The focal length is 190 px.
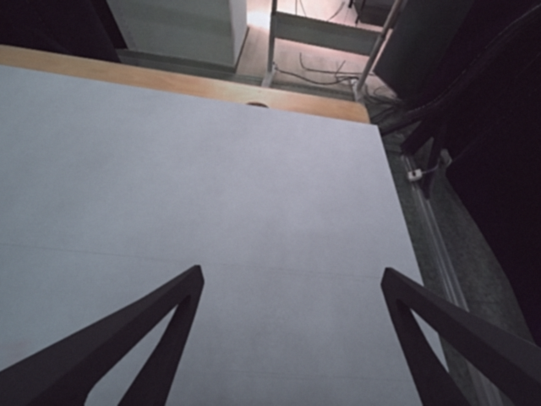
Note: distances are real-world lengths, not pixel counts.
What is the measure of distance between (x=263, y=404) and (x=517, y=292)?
1128 mm

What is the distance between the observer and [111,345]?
57mm

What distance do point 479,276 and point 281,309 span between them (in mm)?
1191

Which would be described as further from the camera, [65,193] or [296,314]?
[65,193]

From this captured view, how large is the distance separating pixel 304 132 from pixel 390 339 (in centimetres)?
32.0

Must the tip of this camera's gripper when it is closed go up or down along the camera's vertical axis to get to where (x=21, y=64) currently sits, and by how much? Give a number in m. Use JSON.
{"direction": "up", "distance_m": 0.309}

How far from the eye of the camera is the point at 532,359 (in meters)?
0.04

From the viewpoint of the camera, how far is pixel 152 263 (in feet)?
0.72

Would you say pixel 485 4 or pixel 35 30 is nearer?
pixel 485 4

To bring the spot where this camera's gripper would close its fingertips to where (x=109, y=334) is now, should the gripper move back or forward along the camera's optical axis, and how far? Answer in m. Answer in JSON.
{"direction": "back", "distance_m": 0.048}

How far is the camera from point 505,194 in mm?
733

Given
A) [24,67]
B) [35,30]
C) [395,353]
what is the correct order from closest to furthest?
[395,353], [24,67], [35,30]

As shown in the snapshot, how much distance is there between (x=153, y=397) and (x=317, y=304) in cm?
16.8

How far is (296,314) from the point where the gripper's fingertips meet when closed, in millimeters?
126

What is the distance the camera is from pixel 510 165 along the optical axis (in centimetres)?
71.5

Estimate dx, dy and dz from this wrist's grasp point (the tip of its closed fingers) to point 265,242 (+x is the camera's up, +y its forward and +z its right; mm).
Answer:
(-9, 133, -17)

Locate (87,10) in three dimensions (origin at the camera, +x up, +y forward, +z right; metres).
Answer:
(0.863, 0.906, -0.810)

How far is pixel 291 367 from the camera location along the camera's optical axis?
0.591 ft

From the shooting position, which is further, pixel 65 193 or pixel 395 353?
pixel 65 193

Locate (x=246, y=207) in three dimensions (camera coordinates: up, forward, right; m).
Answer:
(-0.006, 0.261, -0.030)

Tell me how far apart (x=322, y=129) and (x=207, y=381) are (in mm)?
380

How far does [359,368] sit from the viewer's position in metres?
0.18

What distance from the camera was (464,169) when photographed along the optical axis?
890 millimetres

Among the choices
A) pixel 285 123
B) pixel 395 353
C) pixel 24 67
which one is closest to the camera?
pixel 395 353

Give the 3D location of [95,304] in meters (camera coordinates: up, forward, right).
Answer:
(-0.098, 0.197, -0.167)

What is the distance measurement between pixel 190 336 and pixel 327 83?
183.8cm

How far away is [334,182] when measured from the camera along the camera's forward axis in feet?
0.97
